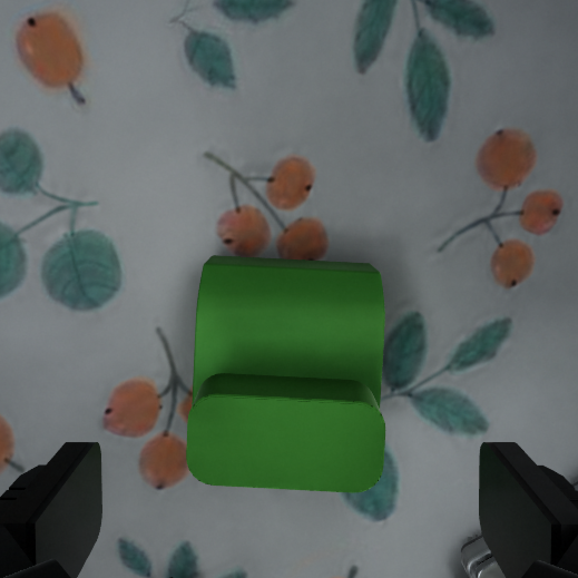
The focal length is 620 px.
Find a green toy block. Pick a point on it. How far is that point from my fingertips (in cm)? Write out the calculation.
Where the fingertips would meet: at (289, 471), depth ≈ 14.7 cm
Green toy block: at (273, 398), depth ≈ 18.3 cm
Forward = object depth − fingertip depth = 18.3 − 14.7 = 3.6 cm
Right of the fingertips ≈ -0.4 cm
Down from the fingertips ≈ -0.7 cm
Straight-line distance = √(forward² + right² + down²) = √(3.6² + (-0.4)² + (-0.7)²) = 3.7 cm
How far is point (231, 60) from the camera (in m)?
0.236
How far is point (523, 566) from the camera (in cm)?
11.4
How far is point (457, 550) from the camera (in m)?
0.246
